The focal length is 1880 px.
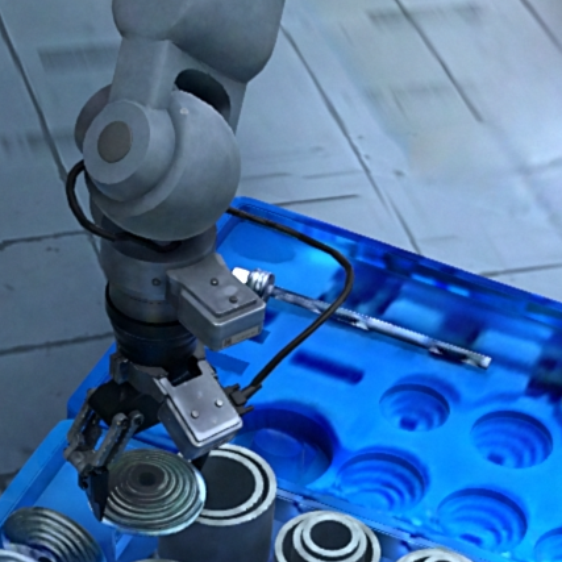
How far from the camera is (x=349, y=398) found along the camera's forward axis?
1627 millimetres

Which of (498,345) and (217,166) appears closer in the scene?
(217,166)

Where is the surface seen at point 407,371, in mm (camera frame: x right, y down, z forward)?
(112, 80, 1660)

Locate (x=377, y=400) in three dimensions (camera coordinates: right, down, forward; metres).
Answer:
(0.083, 0.104, 1.627)

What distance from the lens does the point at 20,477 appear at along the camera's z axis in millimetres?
1493

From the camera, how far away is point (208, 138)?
116.5 centimetres

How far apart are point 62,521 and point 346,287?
0.294 meters

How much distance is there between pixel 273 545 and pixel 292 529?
4.4 centimetres

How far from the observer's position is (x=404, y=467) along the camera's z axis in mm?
1576

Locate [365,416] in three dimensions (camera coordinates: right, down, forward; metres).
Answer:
(0.072, 0.116, 1.610)

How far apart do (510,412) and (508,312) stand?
136 millimetres

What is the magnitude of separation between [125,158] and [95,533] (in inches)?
17.14

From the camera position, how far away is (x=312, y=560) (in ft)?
4.627

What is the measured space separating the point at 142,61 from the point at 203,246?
0.128 meters

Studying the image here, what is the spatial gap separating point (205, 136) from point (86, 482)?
297 mm

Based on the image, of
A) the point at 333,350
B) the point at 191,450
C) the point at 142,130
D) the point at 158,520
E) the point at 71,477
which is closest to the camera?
the point at 142,130

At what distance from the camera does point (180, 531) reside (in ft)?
4.670

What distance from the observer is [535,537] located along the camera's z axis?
1510 mm

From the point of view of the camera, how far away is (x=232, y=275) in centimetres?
120.8

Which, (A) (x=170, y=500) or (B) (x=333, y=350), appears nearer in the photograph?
(A) (x=170, y=500)

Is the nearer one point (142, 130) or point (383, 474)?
point (142, 130)

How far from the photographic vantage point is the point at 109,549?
1.475 meters

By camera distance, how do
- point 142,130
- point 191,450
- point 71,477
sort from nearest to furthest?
point 142,130 < point 191,450 < point 71,477
